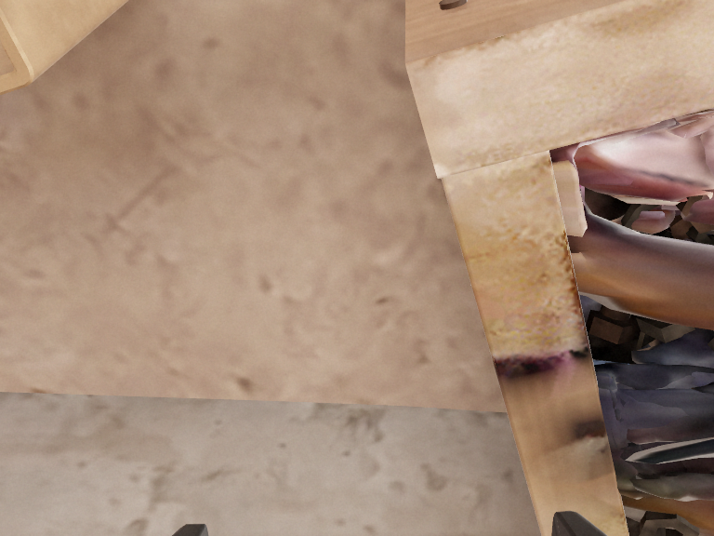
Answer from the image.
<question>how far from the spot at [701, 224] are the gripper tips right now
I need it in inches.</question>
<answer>4.1 inches.</answer>
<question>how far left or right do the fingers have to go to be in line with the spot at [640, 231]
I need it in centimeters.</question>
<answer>Right by 5.9 centimeters.</answer>
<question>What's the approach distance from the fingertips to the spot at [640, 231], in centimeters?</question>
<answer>8.1 centimeters.</answer>
